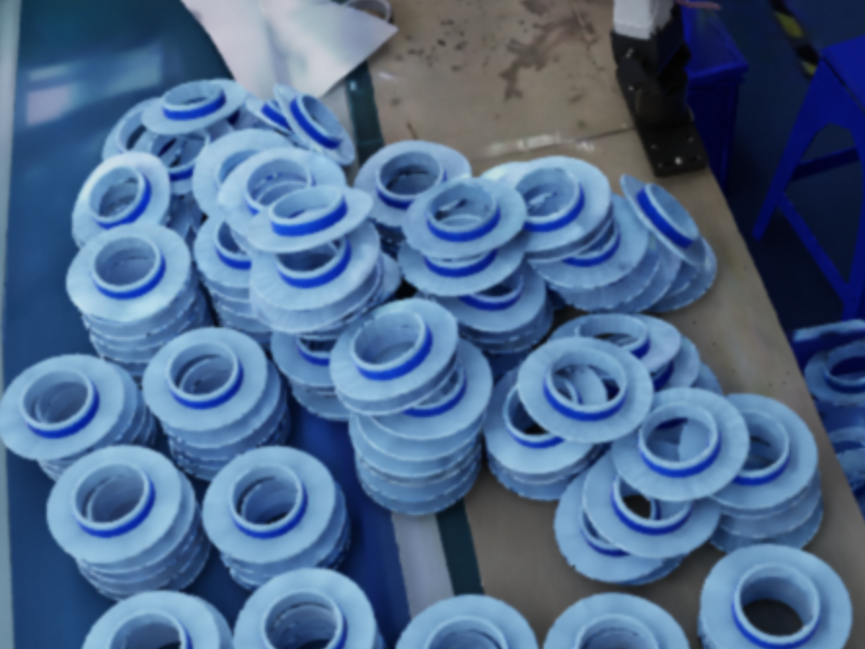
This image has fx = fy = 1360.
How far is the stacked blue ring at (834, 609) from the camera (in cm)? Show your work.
True span ~ 13.4 cm
Edges: (701, 610), (850, 610)
Span in the image = 850 - 701 = 149 px
Depth = focal length * true span / span in the image = 1360 * 13.4 / 149 = 122.3 cm
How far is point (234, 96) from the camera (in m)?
1.690
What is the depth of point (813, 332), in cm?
183.9
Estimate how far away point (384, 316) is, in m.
1.372
